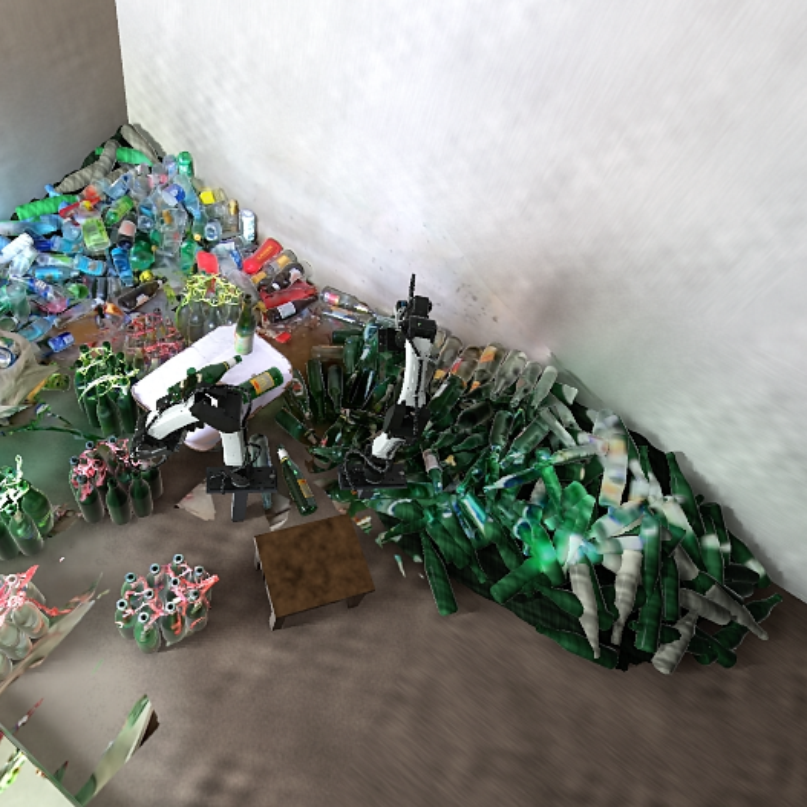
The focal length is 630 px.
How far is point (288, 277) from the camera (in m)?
2.627
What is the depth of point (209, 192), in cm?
269.0
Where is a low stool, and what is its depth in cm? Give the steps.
Position in the image: (322, 561)
Opposite edges: (265, 582), (364, 558)
Size in pixels = √((364 − 265)² + (582 − 558)²) = 102 px
True size ≈ 30.1 cm
Distance = focal length × true size / size in pixels = 630 × 30.1 / 102 = 185.9 cm
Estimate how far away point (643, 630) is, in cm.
197.3
